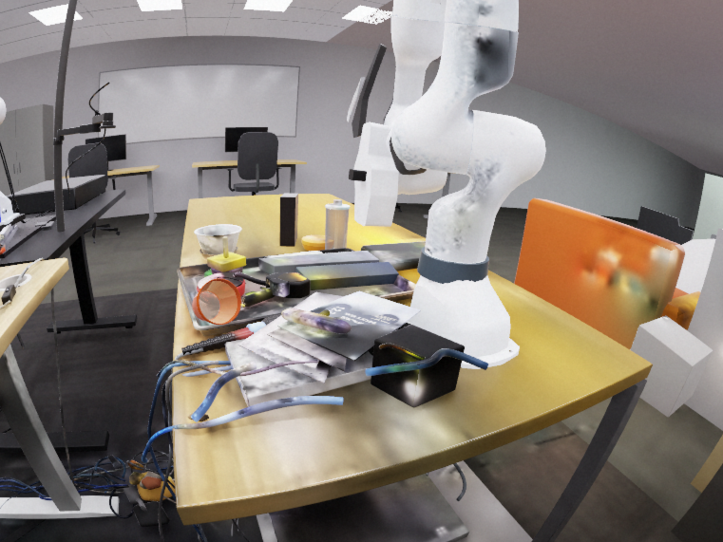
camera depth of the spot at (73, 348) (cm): 167.7
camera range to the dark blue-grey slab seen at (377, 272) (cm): 87.2
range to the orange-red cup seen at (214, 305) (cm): 65.8
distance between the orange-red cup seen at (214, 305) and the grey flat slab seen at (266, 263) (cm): 24.7
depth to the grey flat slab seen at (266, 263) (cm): 88.9
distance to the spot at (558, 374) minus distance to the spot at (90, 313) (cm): -120.1
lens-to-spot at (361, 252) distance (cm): 101.3
